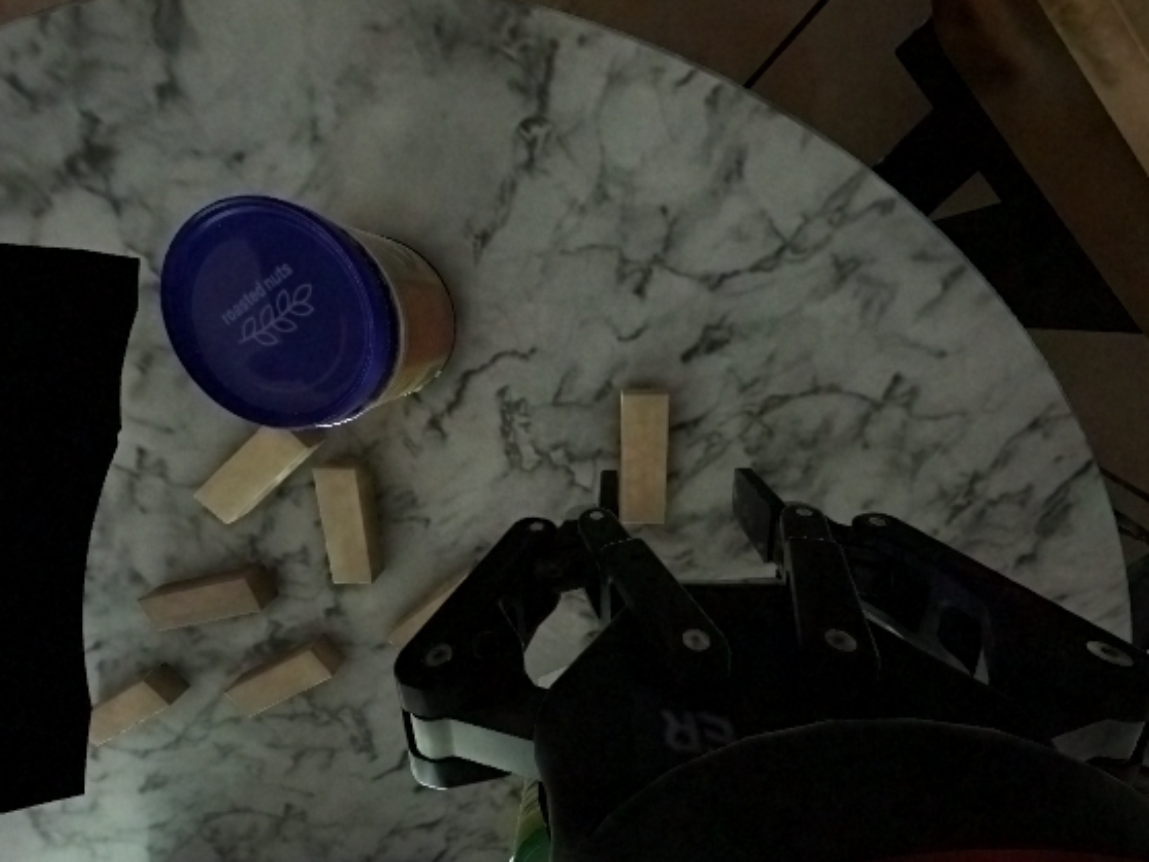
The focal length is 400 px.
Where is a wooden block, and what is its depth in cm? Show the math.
Pixel: (636, 498)
Endpoints: (644, 390), (644, 523)
Size in pixels = 523 - 390 = 133 px
True size ≈ 7.7 cm
Depth = focal length * true size / size in pixels = 400 * 7.7 / 133 = 23.2 cm
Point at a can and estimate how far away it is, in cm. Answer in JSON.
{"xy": [434, 312], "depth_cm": 18.8}
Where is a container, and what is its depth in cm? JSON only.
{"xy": [271, 273], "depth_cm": 14.8}
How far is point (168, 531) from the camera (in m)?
0.253
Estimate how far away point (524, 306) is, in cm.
21.3
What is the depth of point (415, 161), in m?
0.197
